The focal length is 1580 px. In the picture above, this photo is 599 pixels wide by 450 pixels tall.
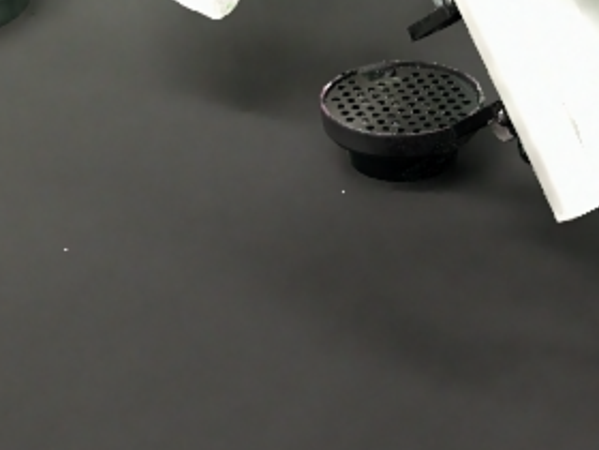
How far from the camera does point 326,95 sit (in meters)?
0.87

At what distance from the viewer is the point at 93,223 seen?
834 mm

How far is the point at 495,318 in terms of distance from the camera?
0.74 m

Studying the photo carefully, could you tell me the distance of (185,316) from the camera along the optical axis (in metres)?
0.76

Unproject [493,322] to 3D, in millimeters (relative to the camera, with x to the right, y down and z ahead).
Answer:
(91, 46, 738)

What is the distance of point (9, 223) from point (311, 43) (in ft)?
0.85

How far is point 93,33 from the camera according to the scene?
103.7 centimetres

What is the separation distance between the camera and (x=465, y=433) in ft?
2.20

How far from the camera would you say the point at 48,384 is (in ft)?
2.36

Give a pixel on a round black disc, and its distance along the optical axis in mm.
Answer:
(398,123), 841 mm

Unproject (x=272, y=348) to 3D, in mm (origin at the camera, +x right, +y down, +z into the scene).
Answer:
(-12, 57, 731)

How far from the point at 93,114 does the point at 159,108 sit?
0.04 metres

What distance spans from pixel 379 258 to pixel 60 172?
20.0 cm

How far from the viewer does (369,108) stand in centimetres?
85.7
